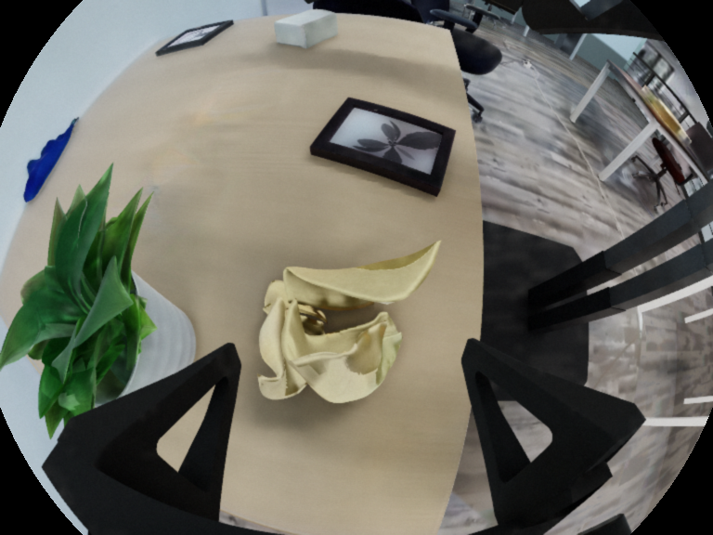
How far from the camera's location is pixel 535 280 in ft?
2.585

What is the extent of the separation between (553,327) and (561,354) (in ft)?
0.604

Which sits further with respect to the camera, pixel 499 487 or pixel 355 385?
pixel 355 385

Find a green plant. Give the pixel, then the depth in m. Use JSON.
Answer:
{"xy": [118, 329], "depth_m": 0.129}

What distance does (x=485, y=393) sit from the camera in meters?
0.089

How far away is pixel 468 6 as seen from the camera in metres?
0.935

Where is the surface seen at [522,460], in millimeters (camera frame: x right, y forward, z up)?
(63, 68, -74)

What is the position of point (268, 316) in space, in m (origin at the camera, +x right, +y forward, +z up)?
(-0.057, 0.162, -0.031)

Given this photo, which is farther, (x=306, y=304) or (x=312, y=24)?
(x=312, y=24)

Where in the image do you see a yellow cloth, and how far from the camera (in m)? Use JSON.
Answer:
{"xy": [296, 354], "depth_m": 0.166}

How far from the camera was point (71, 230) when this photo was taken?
0.098 m

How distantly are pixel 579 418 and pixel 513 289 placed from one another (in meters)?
0.875

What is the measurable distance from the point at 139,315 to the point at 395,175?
0.261m

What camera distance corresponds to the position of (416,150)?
0.284 meters

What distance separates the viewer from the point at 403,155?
0.280m

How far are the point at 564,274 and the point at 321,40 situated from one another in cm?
85.1

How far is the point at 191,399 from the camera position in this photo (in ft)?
0.210

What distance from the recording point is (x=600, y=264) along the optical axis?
1.479ft

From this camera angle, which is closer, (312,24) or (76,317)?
(76,317)
